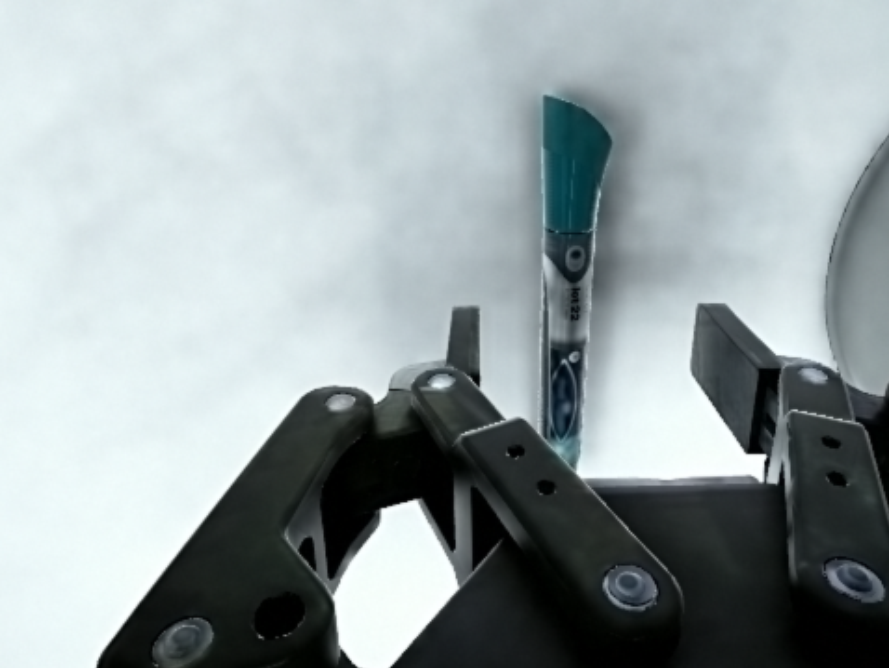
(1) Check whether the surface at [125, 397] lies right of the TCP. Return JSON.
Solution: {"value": false}
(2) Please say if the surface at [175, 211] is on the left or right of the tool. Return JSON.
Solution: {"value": "left"}
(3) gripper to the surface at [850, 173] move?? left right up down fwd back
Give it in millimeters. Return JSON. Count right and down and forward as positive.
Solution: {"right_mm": 95, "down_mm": -35, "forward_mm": 41}
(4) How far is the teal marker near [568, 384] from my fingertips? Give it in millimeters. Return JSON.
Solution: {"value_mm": 40}
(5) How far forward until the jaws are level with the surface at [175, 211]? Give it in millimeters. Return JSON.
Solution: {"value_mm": 41}
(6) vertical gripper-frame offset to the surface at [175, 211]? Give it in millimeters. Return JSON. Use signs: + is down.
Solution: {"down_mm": -25}
